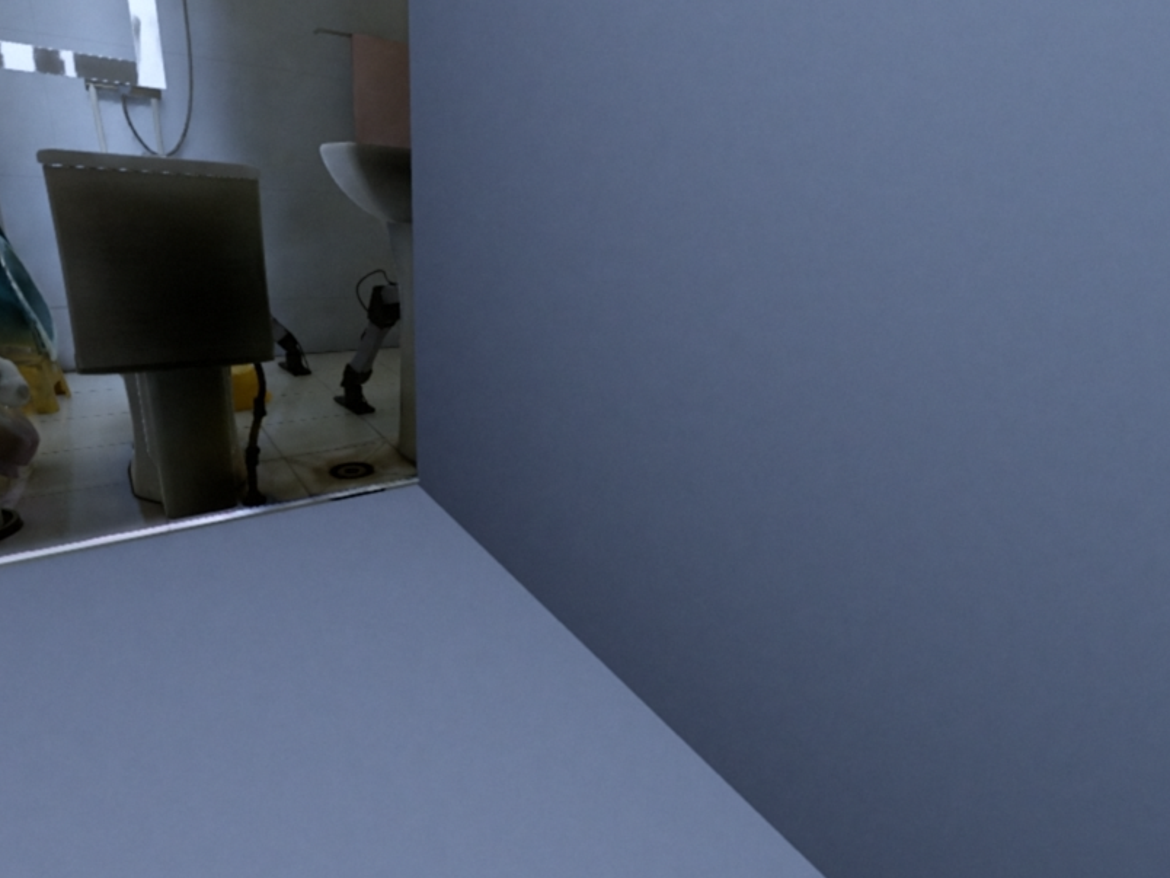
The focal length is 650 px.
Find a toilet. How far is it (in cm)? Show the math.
Pixel: (181, 319)
Endpoints: (150, 172), (184, 518)
Size in pixels = √((184 - 150)² + (518 - 172)²) = 348 px
Real size ≈ 73.3 cm
Distance = focal length · real size / size in pixels = 650 · 73.3 / 348 = 136.9 cm
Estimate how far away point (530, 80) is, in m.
1.08
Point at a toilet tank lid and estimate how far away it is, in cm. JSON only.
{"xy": [192, 168], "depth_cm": 129.7}
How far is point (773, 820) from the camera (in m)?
0.85
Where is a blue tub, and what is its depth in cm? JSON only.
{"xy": [19, 275], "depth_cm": 211.2}
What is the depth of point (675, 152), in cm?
83.3
